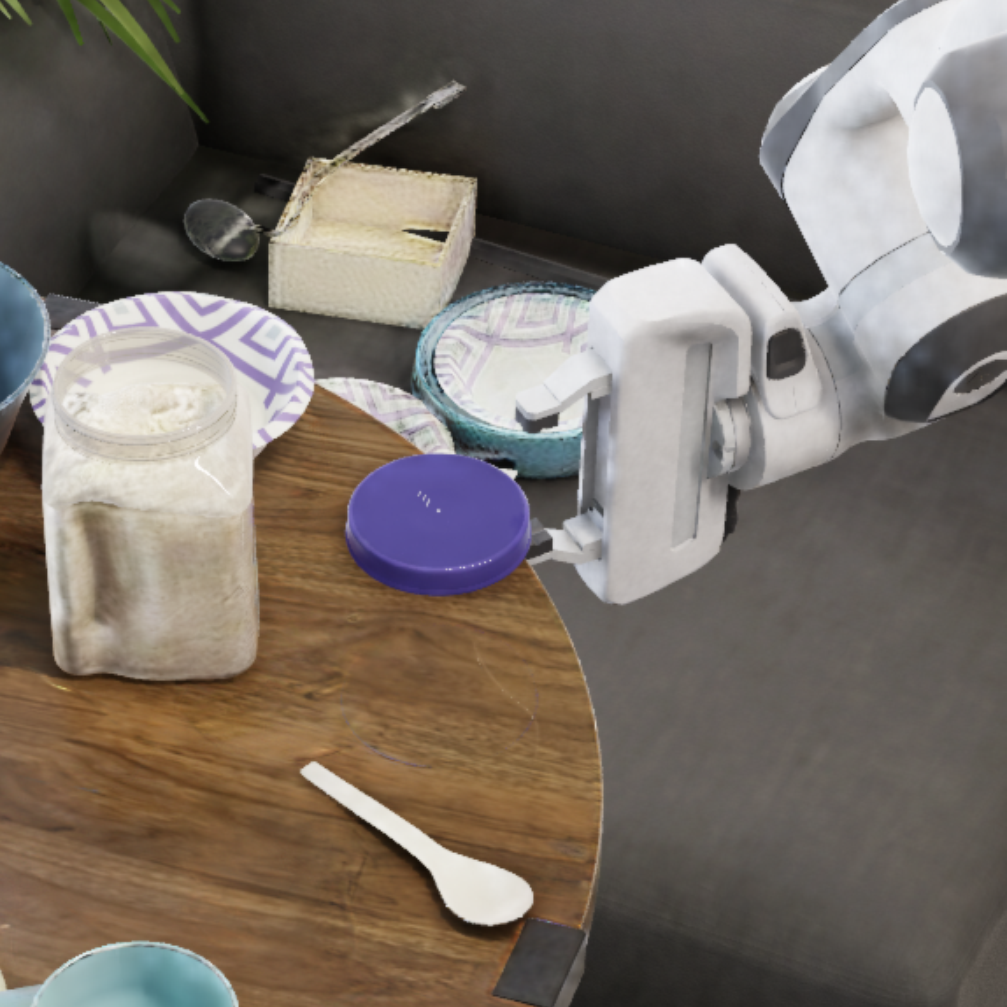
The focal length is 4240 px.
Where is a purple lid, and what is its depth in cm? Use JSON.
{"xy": [483, 532], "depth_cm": 214.1}
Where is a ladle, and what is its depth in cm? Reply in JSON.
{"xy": [207, 221], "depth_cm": 336.9}
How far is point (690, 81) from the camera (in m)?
3.250
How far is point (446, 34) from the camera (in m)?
3.314
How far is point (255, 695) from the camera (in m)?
2.077
